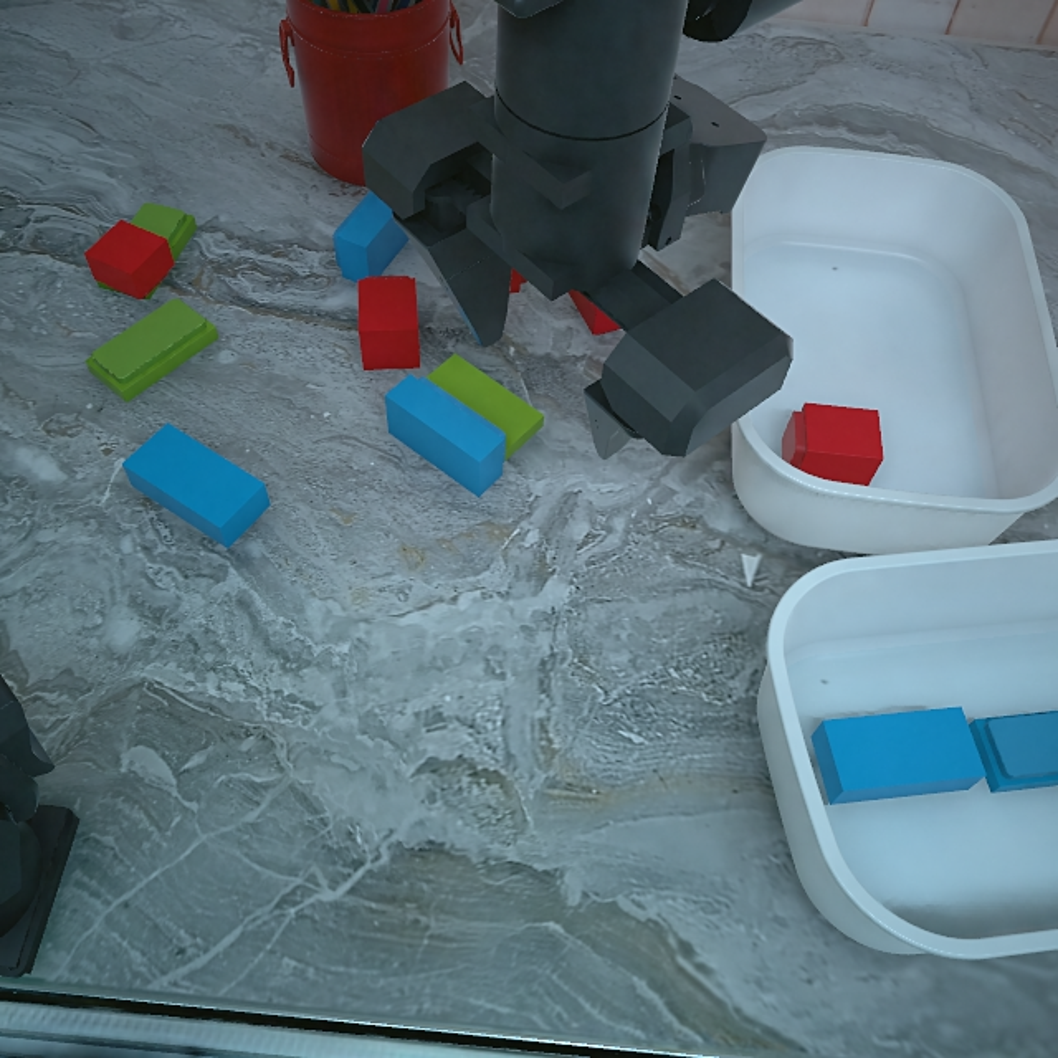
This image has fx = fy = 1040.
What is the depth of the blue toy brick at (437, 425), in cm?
53.1
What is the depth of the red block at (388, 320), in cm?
56.5
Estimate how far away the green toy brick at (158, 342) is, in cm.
56.4
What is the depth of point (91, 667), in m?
0.475
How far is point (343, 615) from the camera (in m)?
0.496
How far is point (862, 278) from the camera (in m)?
0.634
